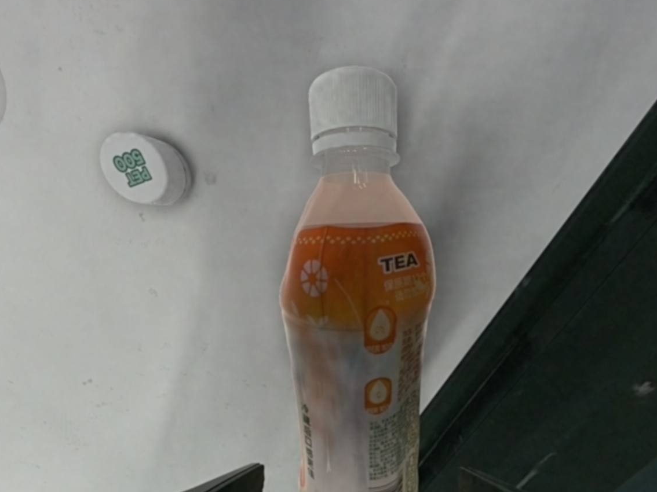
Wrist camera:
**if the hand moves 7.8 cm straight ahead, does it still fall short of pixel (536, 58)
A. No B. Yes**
A

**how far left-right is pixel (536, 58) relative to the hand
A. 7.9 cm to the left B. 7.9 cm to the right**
B

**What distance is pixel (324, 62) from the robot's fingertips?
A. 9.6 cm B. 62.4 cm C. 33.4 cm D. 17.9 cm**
D

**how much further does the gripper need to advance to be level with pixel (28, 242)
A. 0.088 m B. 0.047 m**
B

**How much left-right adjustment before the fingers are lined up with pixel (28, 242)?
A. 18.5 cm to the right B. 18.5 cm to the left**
B

